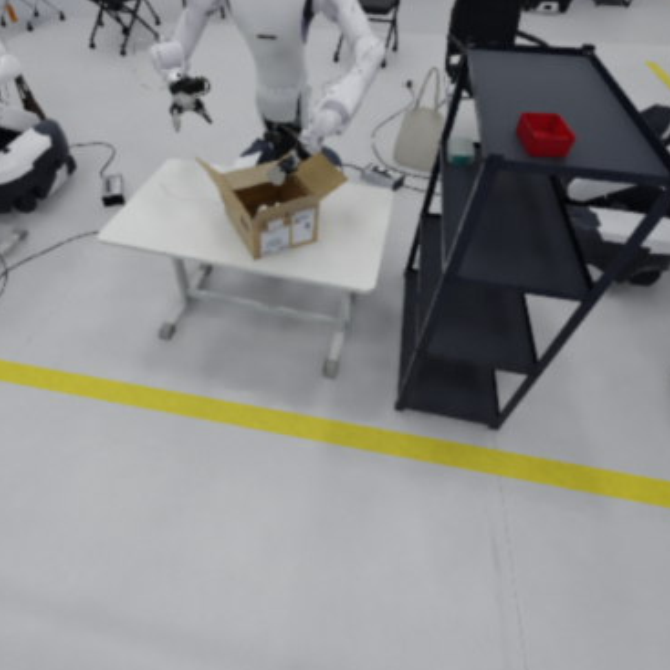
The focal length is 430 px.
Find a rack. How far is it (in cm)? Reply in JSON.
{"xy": [459, 291], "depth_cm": 163.2}
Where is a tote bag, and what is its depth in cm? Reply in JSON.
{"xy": [409, 143], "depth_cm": 283.3}
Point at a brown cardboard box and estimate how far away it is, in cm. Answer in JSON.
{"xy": [287, 218], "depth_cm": 136.3}
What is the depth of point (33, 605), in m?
1.276
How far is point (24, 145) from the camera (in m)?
2.525
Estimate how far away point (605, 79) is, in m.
1.252
